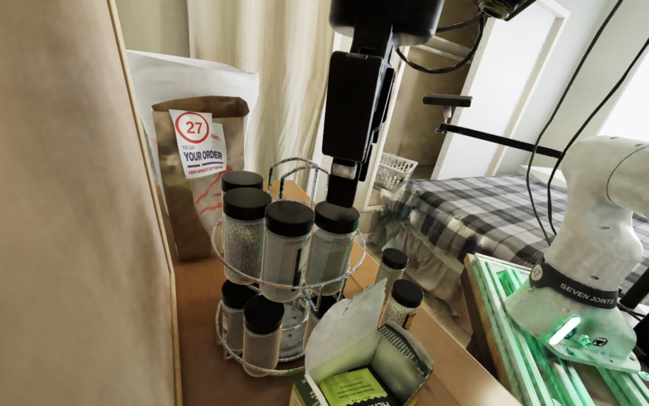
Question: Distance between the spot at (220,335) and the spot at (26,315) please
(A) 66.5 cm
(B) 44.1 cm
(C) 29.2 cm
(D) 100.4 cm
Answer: C

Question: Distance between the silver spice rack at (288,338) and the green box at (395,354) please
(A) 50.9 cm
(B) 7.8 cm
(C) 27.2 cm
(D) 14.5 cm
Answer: D

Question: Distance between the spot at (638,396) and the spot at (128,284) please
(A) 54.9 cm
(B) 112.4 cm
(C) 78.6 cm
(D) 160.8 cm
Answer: C

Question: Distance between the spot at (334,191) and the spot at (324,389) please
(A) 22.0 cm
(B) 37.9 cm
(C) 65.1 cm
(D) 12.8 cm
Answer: A

